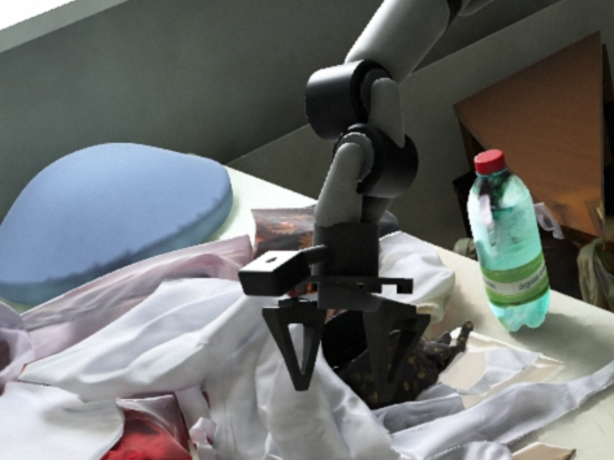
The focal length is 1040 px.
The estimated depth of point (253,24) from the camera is 205 centimetres.
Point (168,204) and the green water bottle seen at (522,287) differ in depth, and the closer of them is the green water bottle seen at (522,287).
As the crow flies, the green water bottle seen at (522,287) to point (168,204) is 67 centimetres.
